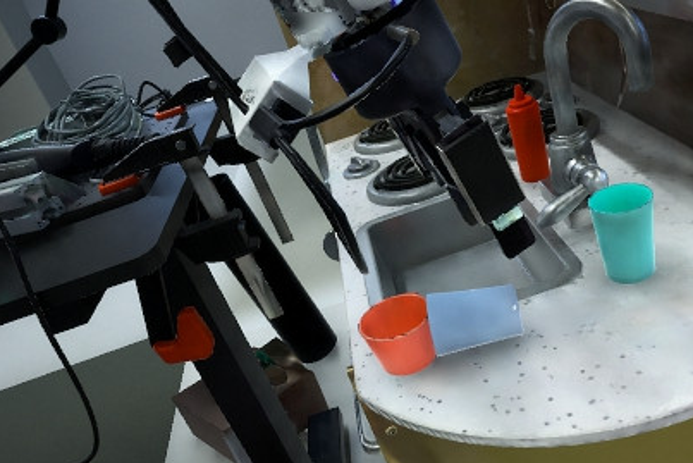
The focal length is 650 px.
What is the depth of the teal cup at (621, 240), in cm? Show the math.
True size ~ 7.8 cm
Endpoints: (620, 184), (623, 283)
Size in the image = sqrt((623 - 620)**2 + (283 - 184)**2) = 99 px
Distance = focal length * true size / size in the image = 650 * 7.8 / 99 = 51.2 cm
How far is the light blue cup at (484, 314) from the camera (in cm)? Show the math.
True size ~ 6.6 cm
Endpoints: (430, 326), (519, 308)
Size in the image = sqrt((519 - 430)**2 + (326 - 308)**2) = 91 px
Distance = focal length * true size / size in the image = 650 * 6.6 / 91 = 47.1 cm
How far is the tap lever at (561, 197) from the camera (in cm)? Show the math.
True size ~ 6.7 cm
Endpoints: (538, 216), (599, 168)
Size in the image = sqrt((599 - 538)**2 + (216 - 168)**2) = 78 px
Distance = focal length * true size / size in the image = 650 * 6.7 / 78 = 55.8 cm
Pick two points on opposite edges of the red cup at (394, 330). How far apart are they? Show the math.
True size ~ 6.4 cm
Endpoints: (389, 297), (403, 375)
Size in the image = sqrt((403 - 389)**2 + (375 - 297)**2) = 79 px
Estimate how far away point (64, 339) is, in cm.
206.1
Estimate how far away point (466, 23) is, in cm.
100.8
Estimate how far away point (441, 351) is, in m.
0.483
